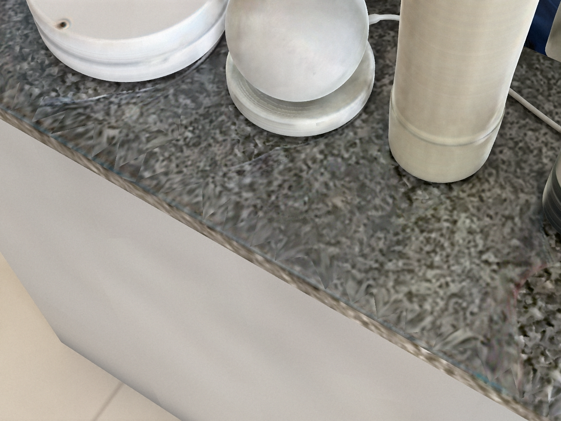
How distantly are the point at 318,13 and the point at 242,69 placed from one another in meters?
0.070

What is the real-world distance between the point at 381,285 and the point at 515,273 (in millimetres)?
89

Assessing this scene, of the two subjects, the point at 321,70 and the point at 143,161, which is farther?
the point at 143,161

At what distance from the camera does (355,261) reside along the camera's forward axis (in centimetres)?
57.9

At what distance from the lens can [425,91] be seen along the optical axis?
52.2 cm

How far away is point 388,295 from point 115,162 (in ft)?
0.711

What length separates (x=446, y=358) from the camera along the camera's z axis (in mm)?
543

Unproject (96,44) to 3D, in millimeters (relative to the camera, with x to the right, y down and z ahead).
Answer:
(-131, -118, 618)

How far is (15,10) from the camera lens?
0.702 m

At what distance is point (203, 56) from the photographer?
67.2cm

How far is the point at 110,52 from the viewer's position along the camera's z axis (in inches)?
24.52

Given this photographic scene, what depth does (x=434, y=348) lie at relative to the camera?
54.6cm

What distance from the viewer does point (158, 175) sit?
0.618 meters

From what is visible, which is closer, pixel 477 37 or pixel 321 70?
pixel 477 37

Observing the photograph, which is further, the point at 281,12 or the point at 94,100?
the point at 94,100

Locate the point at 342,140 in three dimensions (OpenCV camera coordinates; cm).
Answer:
(4.4, -5.0, 62.8)

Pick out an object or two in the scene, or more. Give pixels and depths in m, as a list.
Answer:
- beige thermos bottle (462, 115): 0.531 m
- white cable (534, 111): 0.630 m

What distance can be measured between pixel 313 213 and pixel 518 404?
18.2cm
